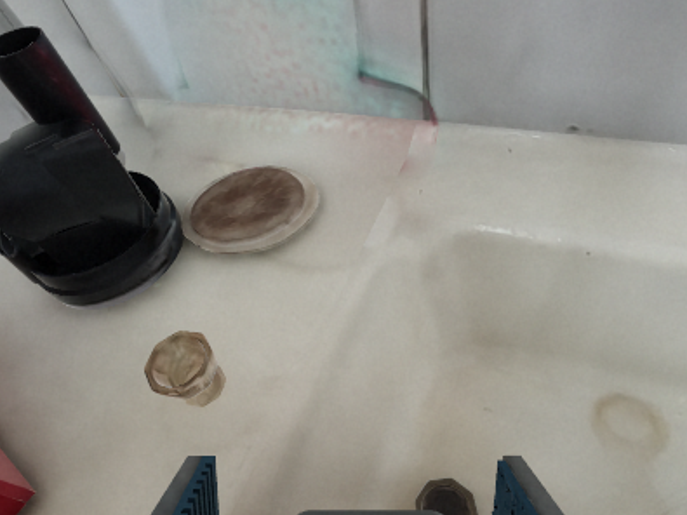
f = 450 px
The side offset from the fingertips to point x=423, y=277 works out to 0.053 meters right.
Lining the jaws up with the small brown glass at x=167, y=373 requires a translation of 0.095 meters left and 0.000 meters up.
The gripper, to aim squarely at the round shallow disc at x=209, y=218, must move in the image up.
The scene depth at the small brown glass at x=167, y=373 is 0.237 meters.
